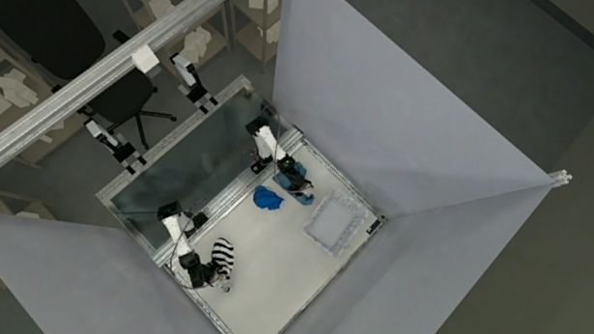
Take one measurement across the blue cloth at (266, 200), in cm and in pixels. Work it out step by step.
True size ≈ 17.7 cm
Edge pixels: (254, 193), (279, 207)
Apparent size = sqrt((279 - 254)^2 + (207 - 193)^2) = 29 px
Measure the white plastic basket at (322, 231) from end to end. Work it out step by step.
True size ≈ 35.2 cm
Edge pixels: (317, 245), (352, 198)
Apparent size = sqrt((352 - 317)^2 + (245 - 198)^2) = 59 px
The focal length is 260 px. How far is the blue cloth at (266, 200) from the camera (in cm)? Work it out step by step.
Depth = focal length * true size / apparent size = 260 * 17.7 / 29 = 158.7 cm
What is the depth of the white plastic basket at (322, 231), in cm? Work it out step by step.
Depth = focal length * true size / apparent size = 260 * 35.2 / 59 = 155.1 cm
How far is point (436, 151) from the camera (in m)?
1.007
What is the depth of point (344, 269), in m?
1.622
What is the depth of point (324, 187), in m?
1.675
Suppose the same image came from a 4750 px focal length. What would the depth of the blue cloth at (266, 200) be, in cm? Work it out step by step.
Depth = focal length * true size / apparent size = 4750 * 17.7 / 29 = 2899.1 cm
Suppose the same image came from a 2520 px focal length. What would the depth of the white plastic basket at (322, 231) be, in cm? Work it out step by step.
Depth = focal length * true size / apparent size = 2520 * 35.2 / 59 = 1503.5 cm
